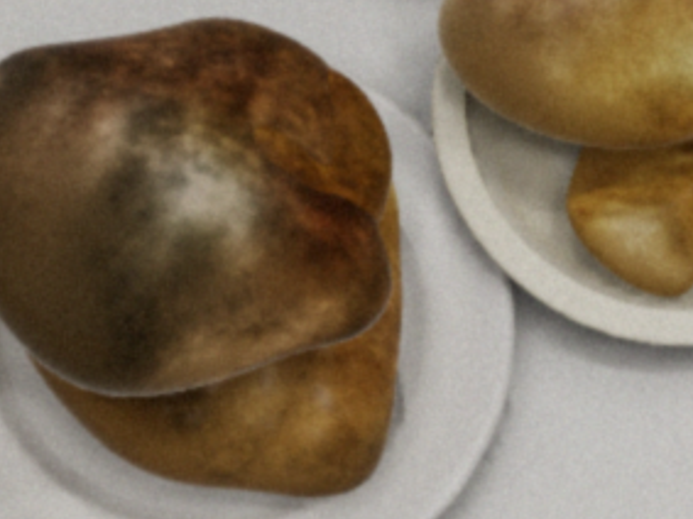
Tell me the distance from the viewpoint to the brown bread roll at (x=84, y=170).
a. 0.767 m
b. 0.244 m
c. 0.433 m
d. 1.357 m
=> a
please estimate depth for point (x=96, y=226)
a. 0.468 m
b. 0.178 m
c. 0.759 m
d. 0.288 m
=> c
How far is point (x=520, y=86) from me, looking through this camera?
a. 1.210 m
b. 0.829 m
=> b
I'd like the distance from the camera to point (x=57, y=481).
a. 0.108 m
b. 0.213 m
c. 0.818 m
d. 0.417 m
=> c
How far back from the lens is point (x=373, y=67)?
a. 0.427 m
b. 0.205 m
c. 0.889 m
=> c
